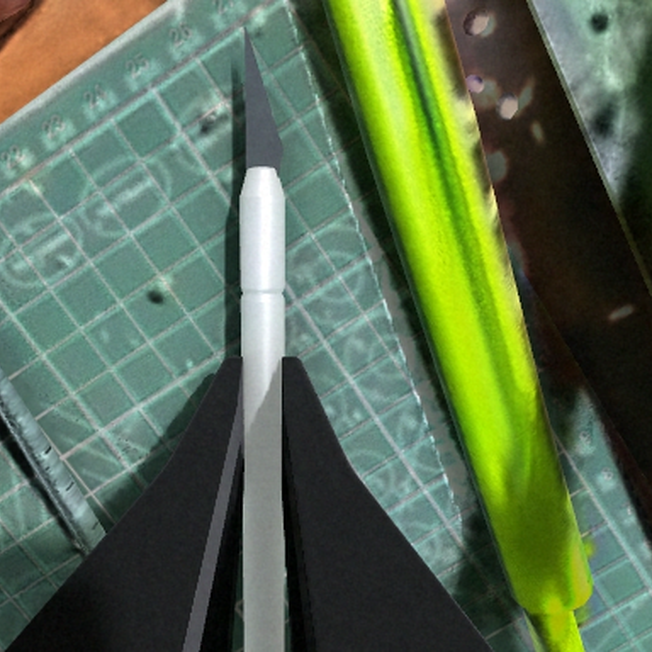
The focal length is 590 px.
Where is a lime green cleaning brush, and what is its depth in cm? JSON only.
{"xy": [447, 204], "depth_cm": 9.8}
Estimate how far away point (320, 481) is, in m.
0.072
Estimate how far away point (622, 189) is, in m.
0.094
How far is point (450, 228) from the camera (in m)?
0.099
